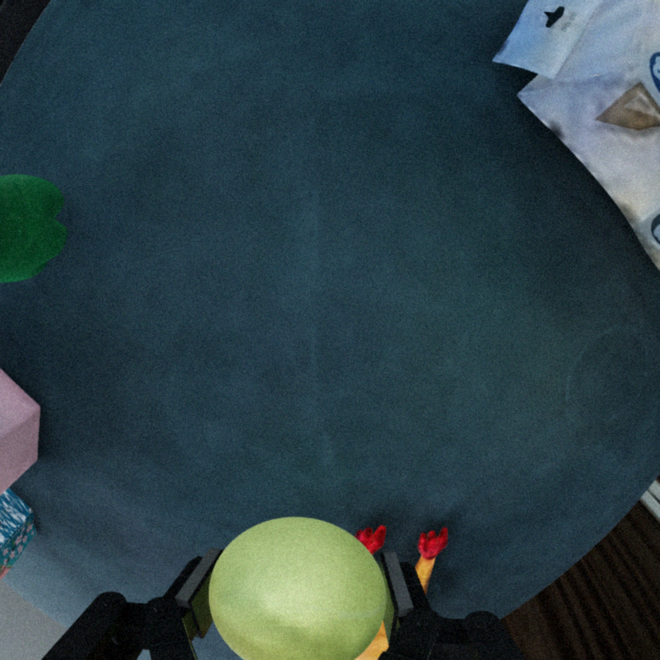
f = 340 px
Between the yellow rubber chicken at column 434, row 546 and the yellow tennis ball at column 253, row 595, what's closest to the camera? the yellow tennis ball
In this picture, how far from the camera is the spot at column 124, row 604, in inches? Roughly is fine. 3 inches
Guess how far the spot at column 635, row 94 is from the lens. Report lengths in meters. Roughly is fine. 0.08 meters
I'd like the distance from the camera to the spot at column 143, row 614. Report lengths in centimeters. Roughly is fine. 7 centimeters
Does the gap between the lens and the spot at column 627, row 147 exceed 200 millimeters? no
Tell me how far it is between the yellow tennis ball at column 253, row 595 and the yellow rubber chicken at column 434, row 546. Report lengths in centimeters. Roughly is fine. 18 centimeters
